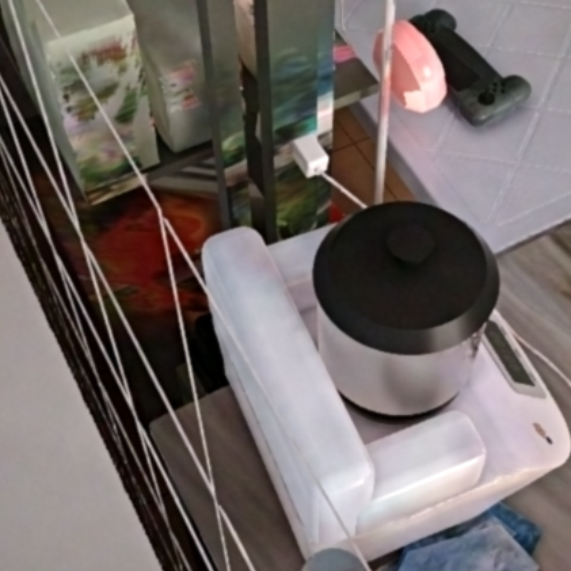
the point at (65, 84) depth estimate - 1.08 meters
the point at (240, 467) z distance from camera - 1.12 meters
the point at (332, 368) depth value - 0.95 meters
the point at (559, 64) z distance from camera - 1.47 meters
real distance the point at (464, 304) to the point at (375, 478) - 0.17 meters
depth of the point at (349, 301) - 0.87 meters
